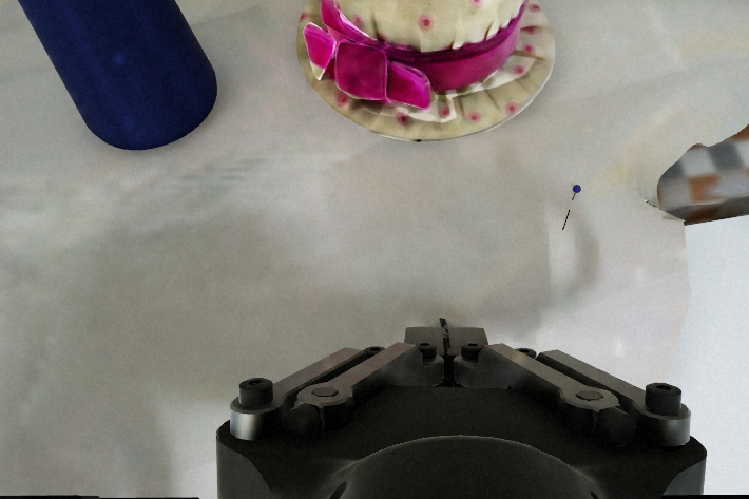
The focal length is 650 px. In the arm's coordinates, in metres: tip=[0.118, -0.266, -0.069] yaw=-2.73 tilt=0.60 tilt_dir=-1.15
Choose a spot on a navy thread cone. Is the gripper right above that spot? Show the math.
Navy thread cone: at (116, 39)
Going straight down, the gripper lands at: (440, 336)
Gap right in the picture ≈ -0.119 m
Gap up in the picture ≈ 0.092 m
Picture right, in the arm's axes = (cos(yaw), sin(yaw)) = (cos(-2.73), sin(-2.73)) = (-0.916, -0.400)
Picture up, in the arm's axes = (-sin(yaw), cos(yaw)) = (0.400, -0.916)
Move = gap right × picture right + gap up × picture up = -0.119 × (-0.916, -0.400) + 0.092 × (0.400, -0.916) = (0.146, -0.037) m
Target = tip + move = (0.118, -0.266) + (0.146, -0.037) = (0.264, -0.303) m
Length of the move = √(0.146² + (-0.037)²) = 0.151 m
Lined up (within 0.02 m)? 0.151 ≥ 0.02, so no
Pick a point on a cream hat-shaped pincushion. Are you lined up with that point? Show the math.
Cream hat-shaped pincushion: at (395, 45)
Going straight down, the gripper lands at: (440, 336)
Gap right in the picture ≈ -0.018 m
Gap up in the picture ≈ 0.108 m
Picture right, in the arm's axes = (cos(yaw), sin(yaw)) = (cos(-2.73), sin(-2.73)) = (-0.916, -0.400)
Picture up, in the arm's axes = (-sin(yaw), cos(yaw)) = (0.400, -0.916)
Move = gap right × picture right + gap up × picture up = -0.018 × (-0.916, -0.400) + 0.108 × (0.400, -0.916) = (0.060, -0.092) m
Target = tip + move = (0.118, -0.266) + (0.060, -0.092) = (0.178, -0.358) m
Length of the move = √(0.060² + (-0.092)²) = 0.110 m
Lined up (within 0.02 m)? 0.110 ≥ 0.02, so no
